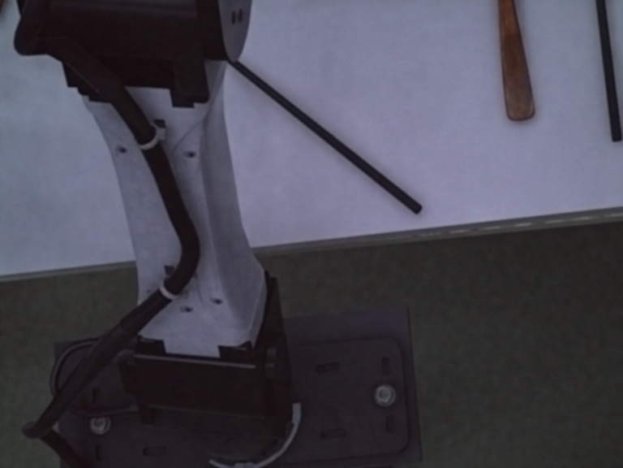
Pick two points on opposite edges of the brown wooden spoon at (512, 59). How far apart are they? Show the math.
Physical size ≈ 1.5 cm
Edge pixels: (501, 61), (526, 58)
Size in pixels = √((526 - 501)² + (61 - 58)²) = 25 px
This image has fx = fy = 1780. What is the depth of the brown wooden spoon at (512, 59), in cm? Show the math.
Distance = focal length · physical size / size in pixels = 1780 · 1.5 / 25 = 106.8 cm
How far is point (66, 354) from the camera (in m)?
1.080
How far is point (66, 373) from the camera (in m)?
1.110
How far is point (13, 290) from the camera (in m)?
1.802
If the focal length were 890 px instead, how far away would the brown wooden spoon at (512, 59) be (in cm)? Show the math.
Distance = focal length · physical size / size in pixels = 890 · 1.5 / 25 = 53.4 cm
